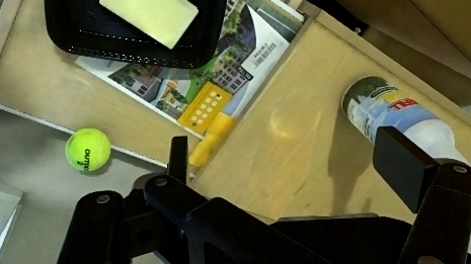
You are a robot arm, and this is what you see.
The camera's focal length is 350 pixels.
| Aim at the pale yellow sponge seen at (149,8) image vertical direction | up |
| the spot at pixel (87,30) depth (cm) | 48.7 |
| the yellow rectangular box seen at (214,101) offset left or right of the jaws (cm) | left by 1.9 |
| the pale yellow sponge seen at (149,8) along-axis distance ahead of gripper (cm) | 32.4 |
| delta to the green ball seen at (82,156) (gripper frame) (cm) | left by 21.6, then down by 17.6, then forward by 30.6 |
| the spot at pixel (87,30) vertical misalignment, end effector frame (cm) | up by 0.2 |
